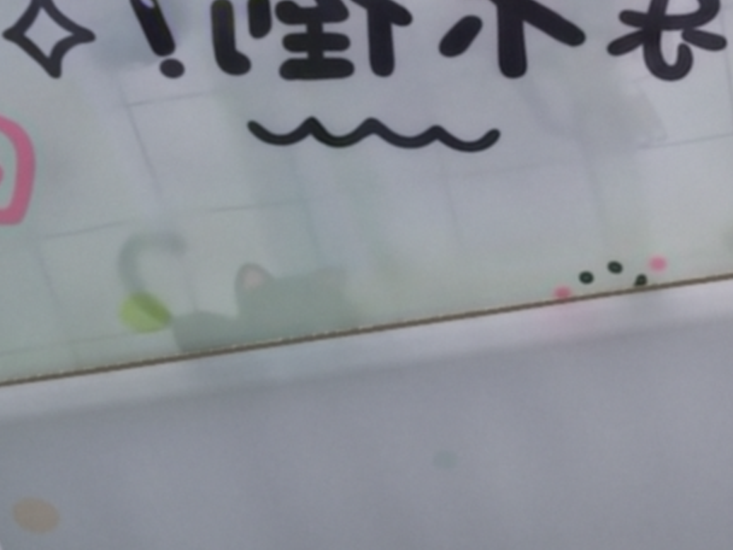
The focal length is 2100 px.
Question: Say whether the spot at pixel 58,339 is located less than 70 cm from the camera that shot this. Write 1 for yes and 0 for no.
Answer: 0

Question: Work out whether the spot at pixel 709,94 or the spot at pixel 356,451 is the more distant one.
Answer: spot at pixel 356,451

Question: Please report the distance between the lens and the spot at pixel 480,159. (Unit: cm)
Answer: 167

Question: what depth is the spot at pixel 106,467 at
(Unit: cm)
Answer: 189

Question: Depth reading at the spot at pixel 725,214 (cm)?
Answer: 169

